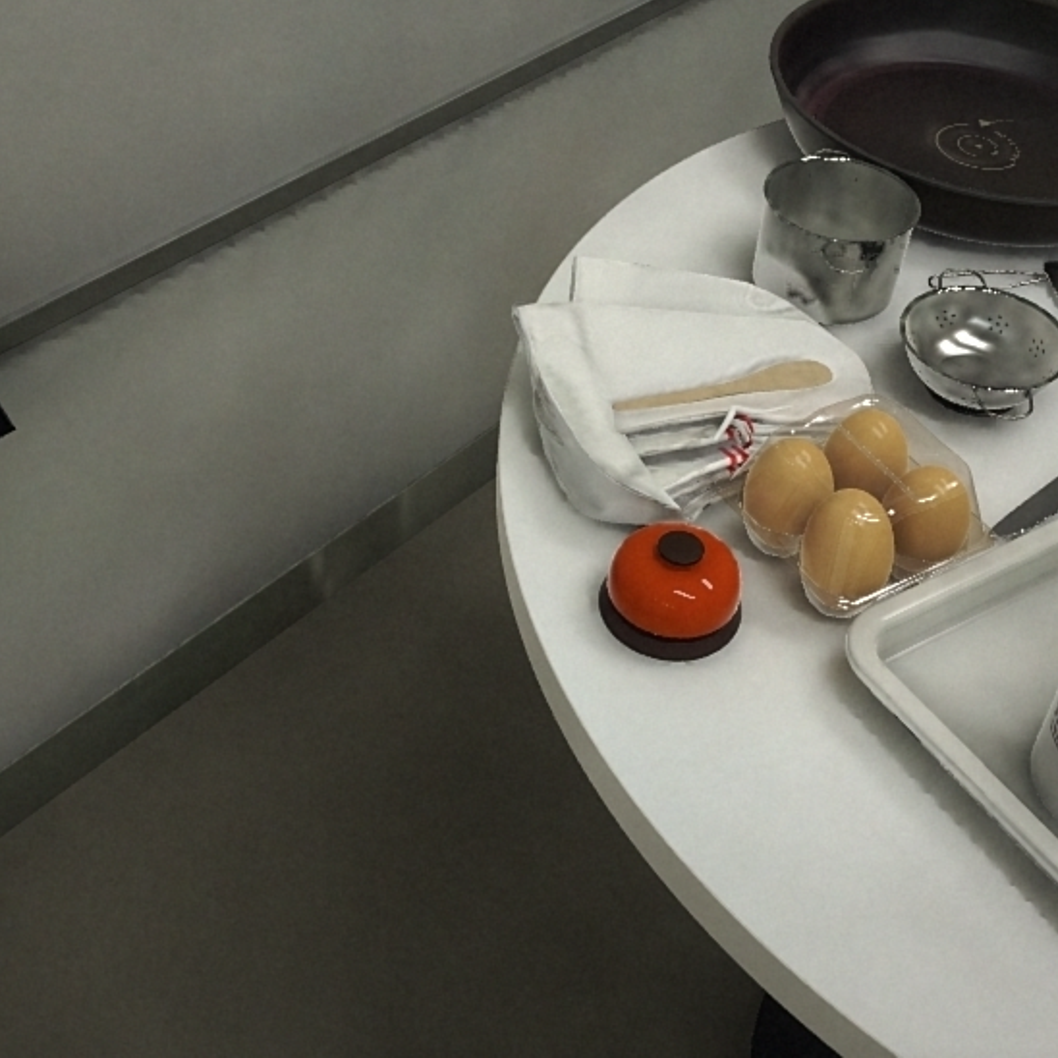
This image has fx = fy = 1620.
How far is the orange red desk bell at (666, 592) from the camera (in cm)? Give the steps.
True span ≈ 7.2 cm
Edge pixels: (598, 592), (740, 592)
Apparent span = 740 - 598 = 142 px
Depth = focal length × true span / apparent span = 1620 × 7.2 / 142 = 82.1 cm
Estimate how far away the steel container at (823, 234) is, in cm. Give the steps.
True span ≈ 9.0 cm
Edge pixels: (762, 214), (903, 261)
Apparent span = √((903 - 762)² + (261 - 214)²) = 149 px
Depth = focal length × true span / apparent span = 1620 × 9.0 / 149 = 97.9 cm
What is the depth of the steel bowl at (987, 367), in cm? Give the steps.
True span ≈ 9.6 cm
Edge pixels: (903, 309), (1048, 386)
Apparent span = √((1048 - 903)² + (386 - 309)²) = 164 px
Depth = focal length × true span / apparent span = 1620 × 9.6 / 164 = 94.8 cm
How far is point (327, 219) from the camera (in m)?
1.466
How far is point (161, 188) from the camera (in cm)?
127.4
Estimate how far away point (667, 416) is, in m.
0.865
